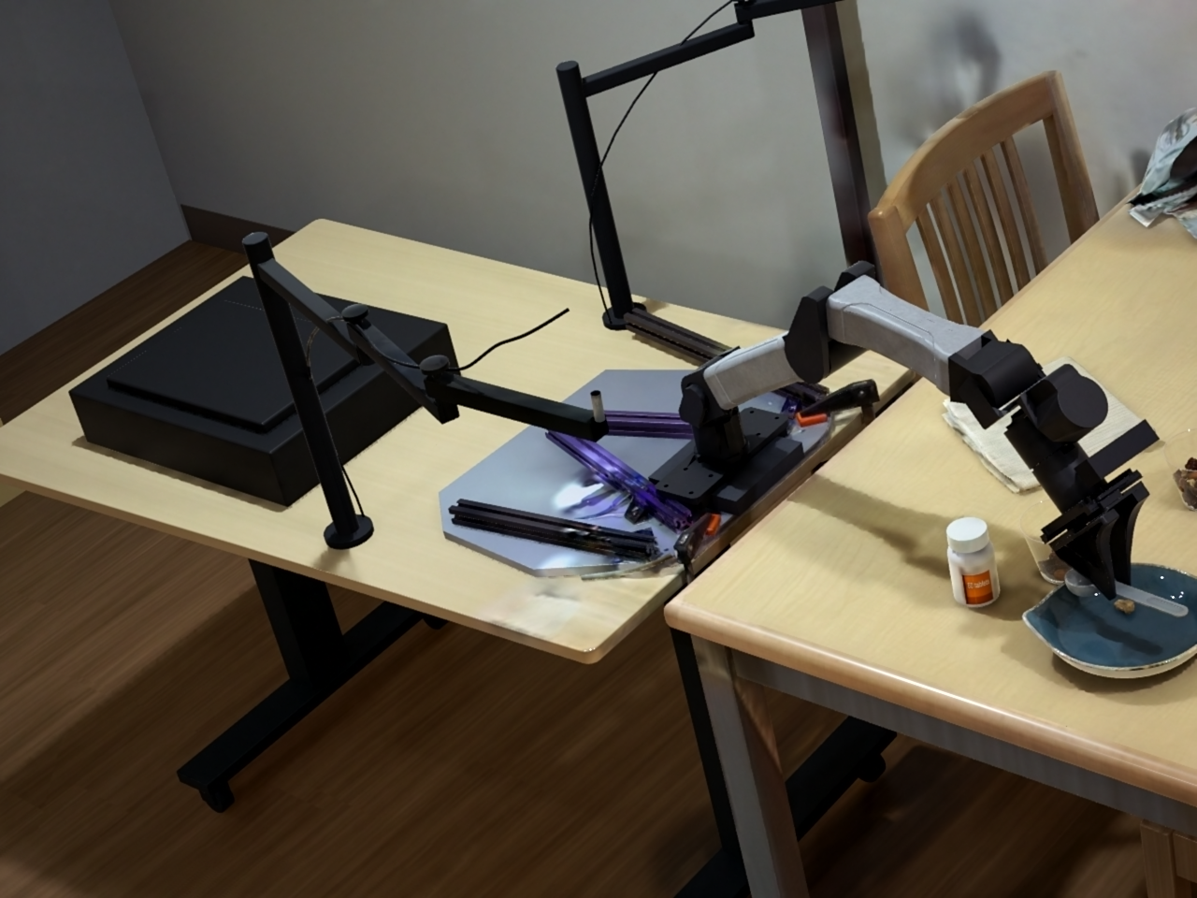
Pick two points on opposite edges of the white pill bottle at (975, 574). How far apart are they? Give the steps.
Physical span ~ 5.0 cm
Edges: (951, 578), (996, 571)
Span in the image = sqrt((996 - 951)**2 + (578 - 571)**2) = 46 px
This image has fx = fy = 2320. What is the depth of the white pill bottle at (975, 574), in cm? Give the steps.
Distance = focal length * physical span / span in the image = 2320 * 5.0 / 46 = 252.2 cm
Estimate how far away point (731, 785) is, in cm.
282.4
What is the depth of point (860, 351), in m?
2.601
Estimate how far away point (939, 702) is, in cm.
244.4
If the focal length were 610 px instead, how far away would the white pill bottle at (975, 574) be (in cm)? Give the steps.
Distance = focal length * physical span / span in the image = 610 * 5.0 / 46 = 66.3 cm
